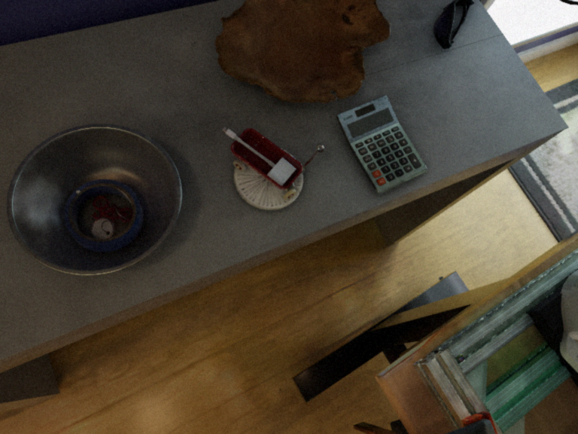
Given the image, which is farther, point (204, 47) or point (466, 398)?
point (204, 47)

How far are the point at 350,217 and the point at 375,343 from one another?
2.279ft

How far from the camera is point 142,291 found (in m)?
0.549

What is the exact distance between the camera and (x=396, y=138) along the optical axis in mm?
679

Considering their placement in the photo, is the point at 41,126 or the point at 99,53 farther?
the point at 99,53

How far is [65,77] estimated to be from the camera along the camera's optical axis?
63.4 centimetres

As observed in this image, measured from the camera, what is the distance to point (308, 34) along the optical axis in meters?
0.730

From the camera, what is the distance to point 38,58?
2.089ft

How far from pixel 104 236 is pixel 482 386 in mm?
520

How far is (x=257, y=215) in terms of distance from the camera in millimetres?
612

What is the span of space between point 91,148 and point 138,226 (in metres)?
0.121

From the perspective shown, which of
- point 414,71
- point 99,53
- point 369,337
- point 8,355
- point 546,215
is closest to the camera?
point 8,355

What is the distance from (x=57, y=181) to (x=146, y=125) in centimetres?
15.0

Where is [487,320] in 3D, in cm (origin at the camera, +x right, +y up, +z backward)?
(26.0, -13.6, -55.2)

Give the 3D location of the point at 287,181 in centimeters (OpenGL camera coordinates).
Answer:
(-0.3, 5.0, -60.0)

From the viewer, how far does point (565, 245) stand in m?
0.664

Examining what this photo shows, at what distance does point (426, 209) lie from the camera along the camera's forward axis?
117.8 centimetres
